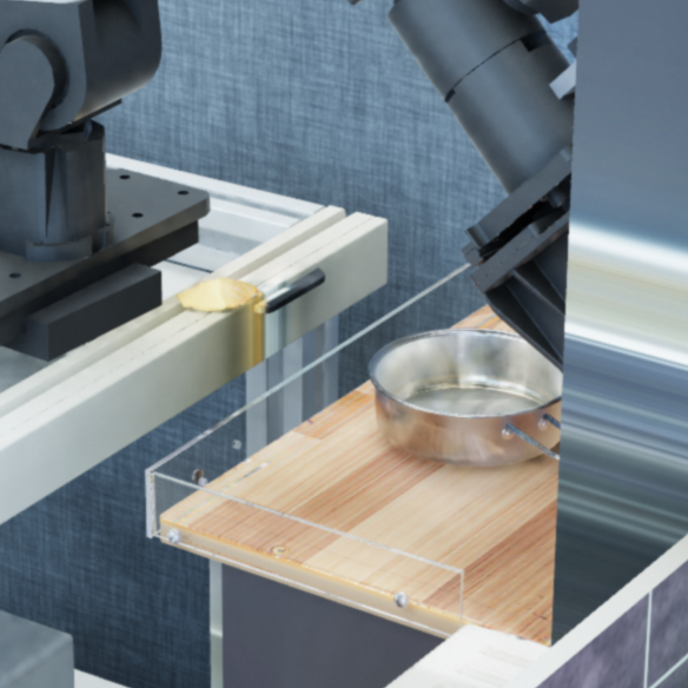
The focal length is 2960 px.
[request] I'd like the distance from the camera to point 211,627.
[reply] 1.35 m
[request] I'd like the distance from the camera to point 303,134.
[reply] 1.81 m
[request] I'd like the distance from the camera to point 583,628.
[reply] 1.04 m
